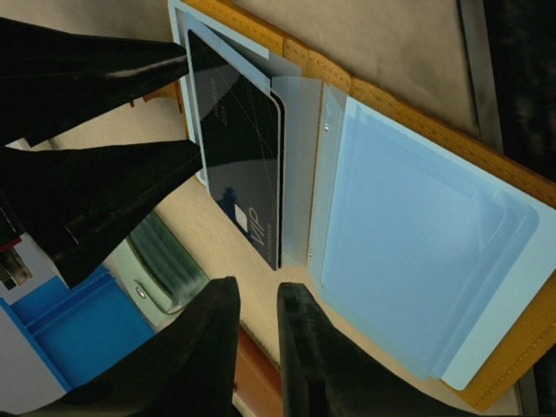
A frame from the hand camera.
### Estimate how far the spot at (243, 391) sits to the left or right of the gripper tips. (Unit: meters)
For the spot at (243, 391): 0.02 meters left.

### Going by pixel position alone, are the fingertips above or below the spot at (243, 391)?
The fingertips appear above the spot at (243, 391) in the picture.

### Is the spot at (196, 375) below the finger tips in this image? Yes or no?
Yes.

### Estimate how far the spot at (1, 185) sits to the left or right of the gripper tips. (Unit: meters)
For the spot at (1, 185): 0.11 meters left.

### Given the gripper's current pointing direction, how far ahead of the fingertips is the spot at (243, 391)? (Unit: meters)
The spot at (243, 391): 0.06 meters.

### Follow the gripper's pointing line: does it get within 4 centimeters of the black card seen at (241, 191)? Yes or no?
Yes.

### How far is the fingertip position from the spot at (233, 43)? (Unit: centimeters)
8 centimeters away.

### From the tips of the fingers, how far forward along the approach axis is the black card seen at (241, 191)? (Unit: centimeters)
5 centimeters more.

